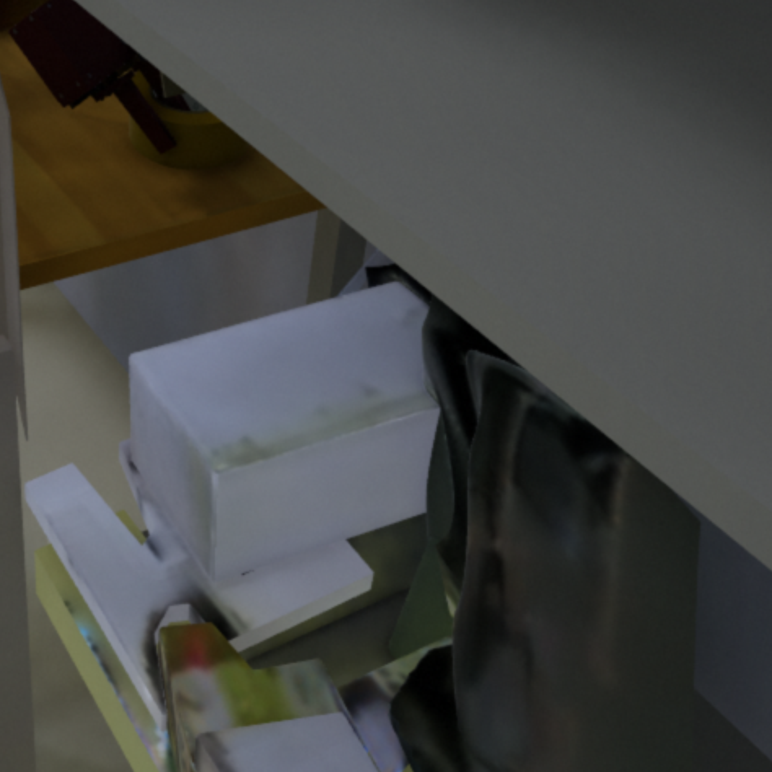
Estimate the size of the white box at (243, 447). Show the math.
Real size: about 26.2 cm
Endpoints: (142, 476), (431, 396)
Size in the image = sqrt((431 - 142)^2 + (476 - 396)^2) = 300 px
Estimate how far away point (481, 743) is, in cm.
88.0
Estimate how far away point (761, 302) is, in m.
0.501
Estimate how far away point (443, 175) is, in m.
0.569
